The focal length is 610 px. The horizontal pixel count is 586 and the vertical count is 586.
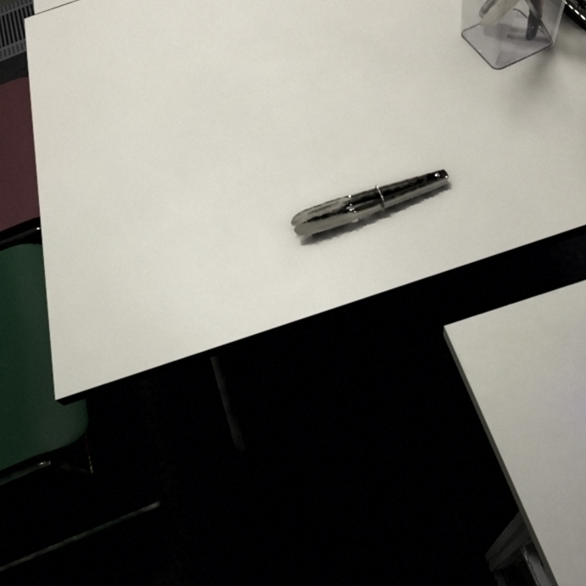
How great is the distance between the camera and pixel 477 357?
0.642 m

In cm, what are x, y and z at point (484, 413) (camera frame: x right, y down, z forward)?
(19.1, 12.0, 61.3)

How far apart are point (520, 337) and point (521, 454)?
122mm

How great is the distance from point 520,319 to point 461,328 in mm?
61

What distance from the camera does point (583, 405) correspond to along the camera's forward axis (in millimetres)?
600

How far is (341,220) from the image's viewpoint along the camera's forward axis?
0.754 meters

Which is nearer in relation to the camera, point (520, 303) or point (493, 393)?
point (493, 393)

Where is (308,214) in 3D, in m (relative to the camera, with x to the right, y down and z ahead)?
(0.019, -0.097, 0.764)

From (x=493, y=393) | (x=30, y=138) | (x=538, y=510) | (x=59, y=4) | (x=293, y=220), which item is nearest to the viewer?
(x=538, y=510)

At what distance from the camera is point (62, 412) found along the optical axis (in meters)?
1.029

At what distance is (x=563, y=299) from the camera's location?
0.656 m

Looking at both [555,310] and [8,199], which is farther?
[8,199]

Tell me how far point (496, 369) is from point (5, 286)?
93.4 cm

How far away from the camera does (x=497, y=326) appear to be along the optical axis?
0.655 metres

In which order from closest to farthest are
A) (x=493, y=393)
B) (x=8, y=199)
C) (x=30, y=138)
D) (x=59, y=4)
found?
1. (x=493, y=393)
2. (x=59, y=4)
3. (x=8, y=199)
4. (x=30, y=138)

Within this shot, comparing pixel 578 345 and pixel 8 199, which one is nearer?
pixel 578 345

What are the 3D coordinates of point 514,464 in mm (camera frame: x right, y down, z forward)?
(211, 163, 585)

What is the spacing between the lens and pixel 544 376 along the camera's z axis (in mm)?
621

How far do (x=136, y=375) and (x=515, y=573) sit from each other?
838 millimetres

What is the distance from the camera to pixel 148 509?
1.365m

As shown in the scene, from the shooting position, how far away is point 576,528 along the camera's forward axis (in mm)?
550

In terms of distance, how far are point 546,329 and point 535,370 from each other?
4.8cm

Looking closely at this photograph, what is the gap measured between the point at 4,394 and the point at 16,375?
0.038 m
